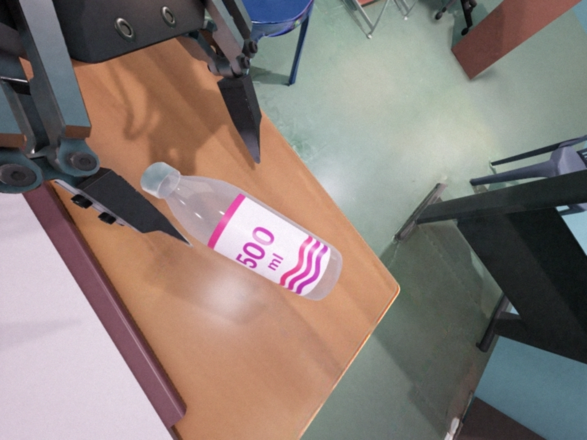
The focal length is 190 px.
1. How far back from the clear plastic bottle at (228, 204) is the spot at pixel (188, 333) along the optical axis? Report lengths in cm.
3.1
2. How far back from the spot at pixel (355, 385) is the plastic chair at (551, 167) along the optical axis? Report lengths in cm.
17.4
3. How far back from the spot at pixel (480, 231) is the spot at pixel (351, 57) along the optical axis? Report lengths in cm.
31.9
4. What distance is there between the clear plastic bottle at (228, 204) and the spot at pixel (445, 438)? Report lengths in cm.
186.6
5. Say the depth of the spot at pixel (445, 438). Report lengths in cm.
109.4
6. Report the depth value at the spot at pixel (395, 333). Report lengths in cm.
109.4
